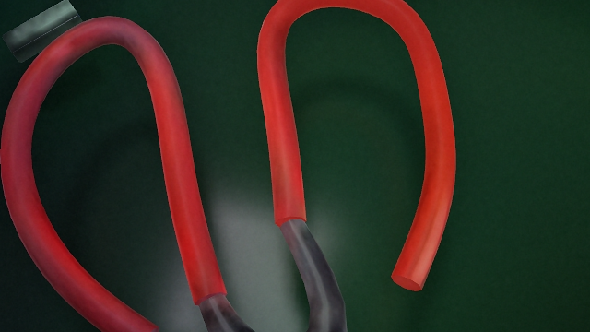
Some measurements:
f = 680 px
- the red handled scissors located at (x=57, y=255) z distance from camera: 5 in.
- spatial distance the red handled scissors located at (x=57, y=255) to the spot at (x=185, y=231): 1 in.
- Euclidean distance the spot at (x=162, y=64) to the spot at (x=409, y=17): 2 in.
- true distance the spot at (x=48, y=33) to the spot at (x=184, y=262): 3 in.
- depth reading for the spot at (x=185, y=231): 5 in.
